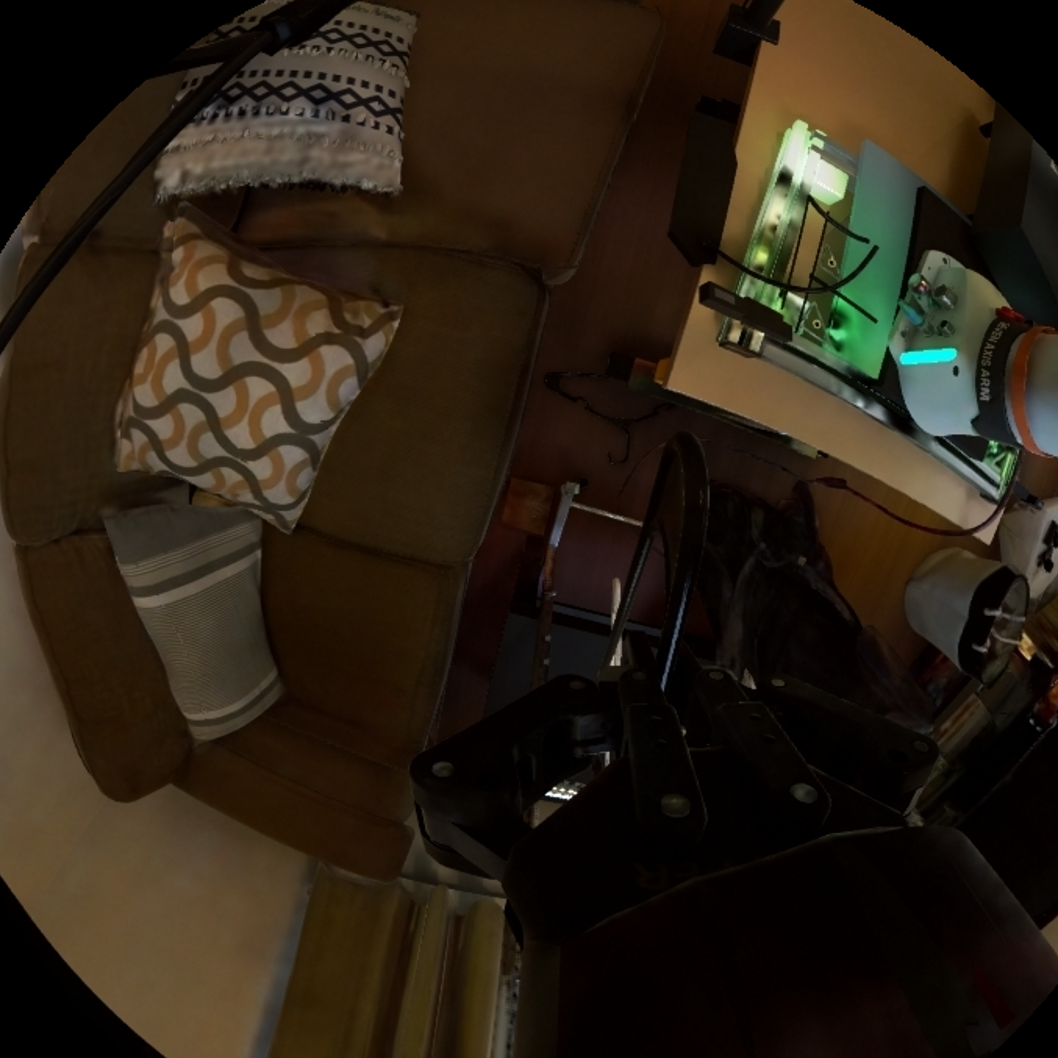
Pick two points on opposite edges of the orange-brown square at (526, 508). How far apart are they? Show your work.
Real span ≈ 13.7 cm
Edge pixels: (521, 529), (533, 482)
Span in the image = √((533 − 521)² + (529 − 482)²) = 49 px
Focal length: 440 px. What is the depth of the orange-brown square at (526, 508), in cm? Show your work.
Distance = focal length × real span / span in the image = 440 × 13.7 / 49 = 123.0 cm
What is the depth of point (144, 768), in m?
0.67
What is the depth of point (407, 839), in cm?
93.9
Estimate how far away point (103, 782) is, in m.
0.57
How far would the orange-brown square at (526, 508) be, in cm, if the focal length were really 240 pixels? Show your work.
Distance = focal length × real span / span in the image = 240 × 13.7 / 49 = 67.1 cm
